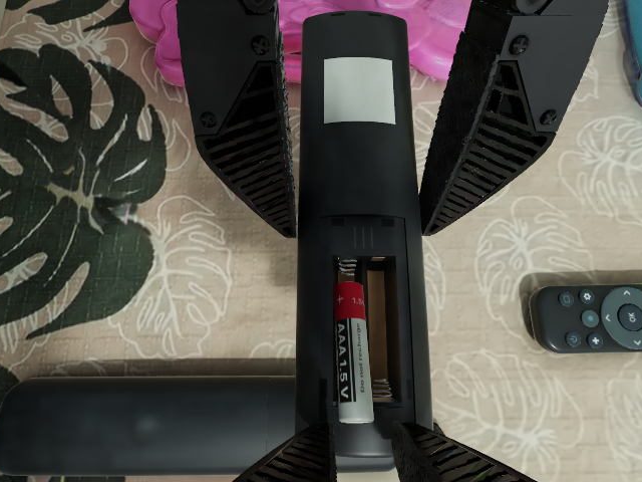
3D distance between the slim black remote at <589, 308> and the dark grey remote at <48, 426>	29.2 centimetres
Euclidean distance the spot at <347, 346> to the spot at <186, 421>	11.4 centimetres
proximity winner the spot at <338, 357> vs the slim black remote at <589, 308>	the spot at <338, 357>
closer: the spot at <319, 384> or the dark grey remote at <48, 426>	the spot at <319, 384>
